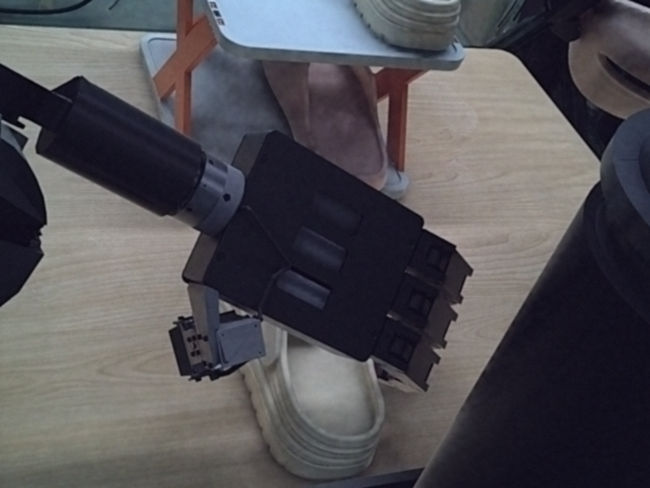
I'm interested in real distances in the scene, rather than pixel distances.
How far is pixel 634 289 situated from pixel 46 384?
1.485ft

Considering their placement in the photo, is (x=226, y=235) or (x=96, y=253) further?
(x=96, y=253)

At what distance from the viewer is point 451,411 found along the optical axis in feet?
2.820

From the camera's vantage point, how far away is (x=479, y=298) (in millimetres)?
978

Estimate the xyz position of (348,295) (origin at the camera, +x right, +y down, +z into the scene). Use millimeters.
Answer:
(15, 34, 663)

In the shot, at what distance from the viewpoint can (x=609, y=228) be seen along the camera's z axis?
20.59 inches

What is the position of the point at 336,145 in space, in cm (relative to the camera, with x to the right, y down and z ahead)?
(1.1, -10.0, 102.9)

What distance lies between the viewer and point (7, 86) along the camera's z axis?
0.535 metres

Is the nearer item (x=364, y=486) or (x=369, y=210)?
(x=369, y=210)

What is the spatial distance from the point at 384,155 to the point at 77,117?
1.681 feet

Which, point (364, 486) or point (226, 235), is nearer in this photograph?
point (226, 235)

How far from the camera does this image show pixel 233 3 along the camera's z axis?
905 millimetres

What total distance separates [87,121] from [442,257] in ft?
0.861

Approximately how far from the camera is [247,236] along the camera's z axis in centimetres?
62.4

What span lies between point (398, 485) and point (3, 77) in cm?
70.1

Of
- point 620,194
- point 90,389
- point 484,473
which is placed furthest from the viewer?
point 90,389

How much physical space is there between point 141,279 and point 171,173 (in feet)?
0.966

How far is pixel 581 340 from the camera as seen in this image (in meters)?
0.524

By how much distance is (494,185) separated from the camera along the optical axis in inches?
44.30

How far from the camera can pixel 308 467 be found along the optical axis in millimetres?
750

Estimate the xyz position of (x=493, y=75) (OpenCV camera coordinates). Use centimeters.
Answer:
(21.6, -21.6, 130.7)

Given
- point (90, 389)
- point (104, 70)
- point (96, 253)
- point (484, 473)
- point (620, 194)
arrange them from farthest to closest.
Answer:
point (104, 70) > point (96, 253) > point (90, 389) > point (484, 473) > point (620, 194)

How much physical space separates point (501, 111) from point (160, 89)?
437mm
